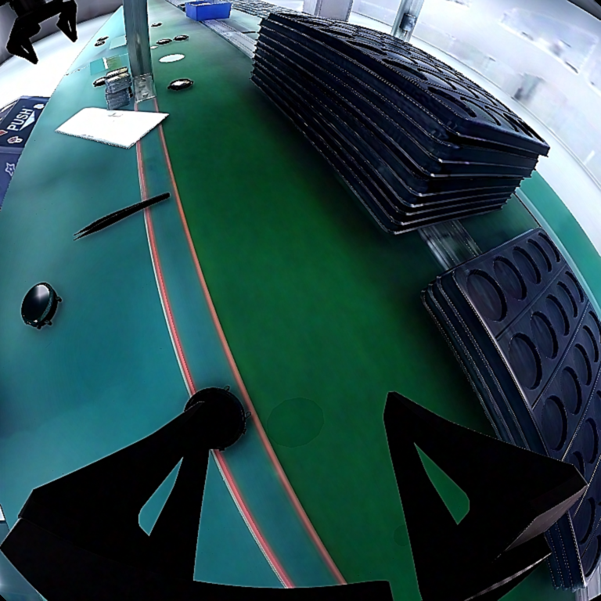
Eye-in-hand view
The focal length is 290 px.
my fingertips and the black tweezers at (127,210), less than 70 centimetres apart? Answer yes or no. yes
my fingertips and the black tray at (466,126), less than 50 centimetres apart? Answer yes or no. yes
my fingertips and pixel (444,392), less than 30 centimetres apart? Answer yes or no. yes
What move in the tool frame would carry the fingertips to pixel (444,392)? right 13.6 centimetres, down 8.3 centimetres, forward 9.7 centimetres
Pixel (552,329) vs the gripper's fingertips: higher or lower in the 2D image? higher
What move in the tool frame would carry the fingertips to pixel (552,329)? right 26.7 centimetres, down 2.8 centimetres, forward 10.1 centimetres
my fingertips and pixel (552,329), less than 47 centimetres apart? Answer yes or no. yes
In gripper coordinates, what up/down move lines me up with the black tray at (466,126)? up 14.5 centimetres
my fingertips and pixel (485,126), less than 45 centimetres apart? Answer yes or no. yes
